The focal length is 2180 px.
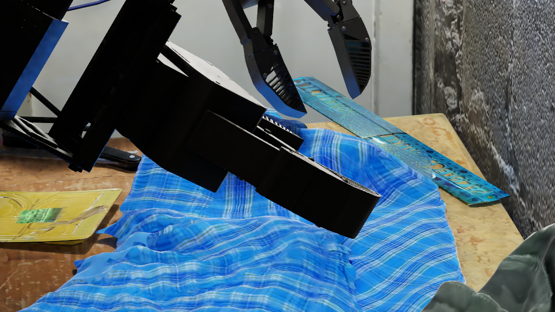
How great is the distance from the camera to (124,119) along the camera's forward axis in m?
1.15

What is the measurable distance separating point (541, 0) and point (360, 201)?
20.49 inches

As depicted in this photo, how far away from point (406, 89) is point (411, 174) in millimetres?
343

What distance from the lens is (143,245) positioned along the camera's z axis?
1662 millimetres

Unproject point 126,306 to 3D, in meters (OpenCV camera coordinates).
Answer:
(-0.107, 0.107, 1.549)

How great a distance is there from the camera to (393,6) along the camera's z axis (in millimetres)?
2099

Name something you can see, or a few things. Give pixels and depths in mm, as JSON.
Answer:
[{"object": "yellow rectangular panel", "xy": [37, 214], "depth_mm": 1757}]

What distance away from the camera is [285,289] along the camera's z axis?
5.171 feet

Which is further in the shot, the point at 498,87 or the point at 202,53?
the point at 202,53

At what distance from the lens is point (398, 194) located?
177.6 cm

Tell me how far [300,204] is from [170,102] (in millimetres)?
87

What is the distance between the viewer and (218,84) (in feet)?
3.74

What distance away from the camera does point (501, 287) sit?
4.372 ft

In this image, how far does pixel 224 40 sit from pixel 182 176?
0.95 metres

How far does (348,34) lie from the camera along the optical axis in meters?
1.81

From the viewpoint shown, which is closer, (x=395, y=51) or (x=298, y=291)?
(x=298, y=291)

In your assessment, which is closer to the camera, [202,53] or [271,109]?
[271,109]

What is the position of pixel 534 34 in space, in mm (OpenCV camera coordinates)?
(197, -93, 1676)
